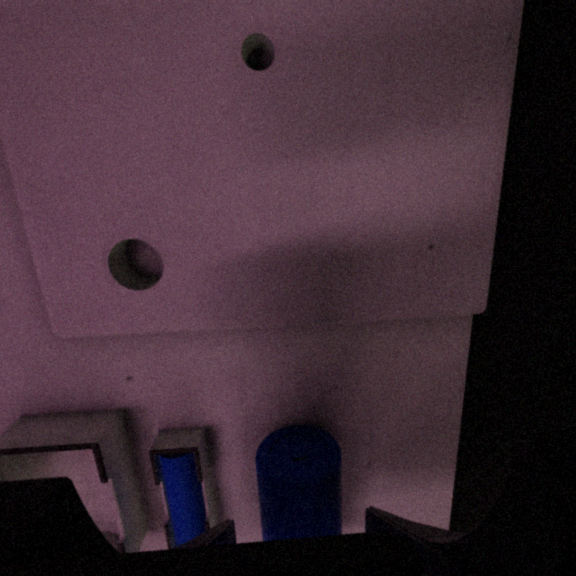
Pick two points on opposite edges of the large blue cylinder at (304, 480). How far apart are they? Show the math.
True span ~ 3.1 cm
Opposite edges: (258, 485), (341, 477)
Apparent span = sqrt((341 - 258)**2 + (485 - 477)**2) = 83 px
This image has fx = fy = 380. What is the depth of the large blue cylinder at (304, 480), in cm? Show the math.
Depth = focal length * true span / apparent span = 380 * 3.1 / 83 = 14.2 cm
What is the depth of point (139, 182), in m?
0.114
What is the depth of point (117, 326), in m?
0.128
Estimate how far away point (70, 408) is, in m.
0.152
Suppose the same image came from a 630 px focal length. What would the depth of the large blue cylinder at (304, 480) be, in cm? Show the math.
Depth = focal length * true span / apparent span = 630 * 3.1 / 83 = 23.5 cm
